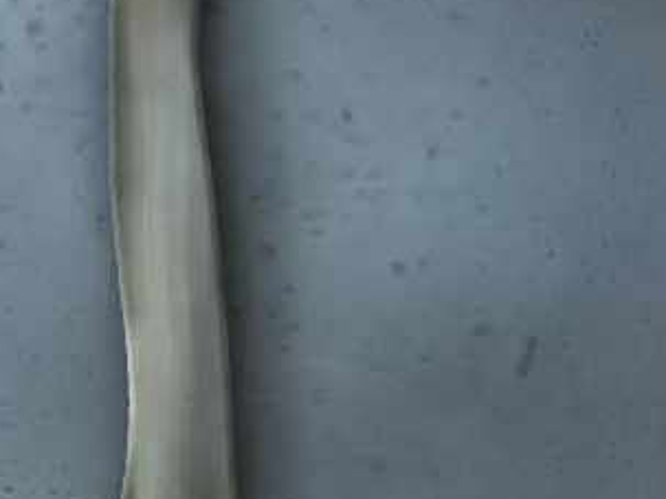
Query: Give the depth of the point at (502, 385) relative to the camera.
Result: 15.6cm
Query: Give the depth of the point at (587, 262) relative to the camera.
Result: 15.5cm
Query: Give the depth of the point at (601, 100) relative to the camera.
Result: 14.6cm
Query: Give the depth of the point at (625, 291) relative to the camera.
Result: 16.0cm
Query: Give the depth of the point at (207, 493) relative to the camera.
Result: 13.7cm
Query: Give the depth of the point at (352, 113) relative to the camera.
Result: 13.1cm
